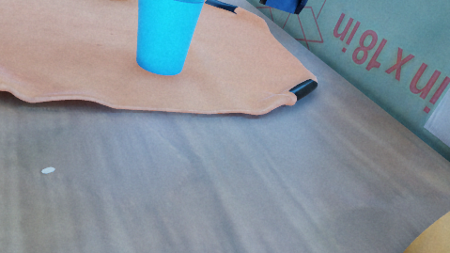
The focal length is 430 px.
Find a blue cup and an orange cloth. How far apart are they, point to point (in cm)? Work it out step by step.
Blue cup: pixel (155, 35), depth ≈ 27.7 cm
Orange cloth: pixel (17, 42), depth ≈ 27.7 cm
Gap in the image plane ≈ 8.8 cm
Depth gap = 27.7 - 27.7 = 0.0 cm
Distance = sqrt(gap in the image plane^2 + depth gap^2) = sqrt(8.8^2 + 0.0^2) = 8.8 cm
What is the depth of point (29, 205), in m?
0.167
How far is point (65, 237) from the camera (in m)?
0.158
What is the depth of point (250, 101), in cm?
29.9
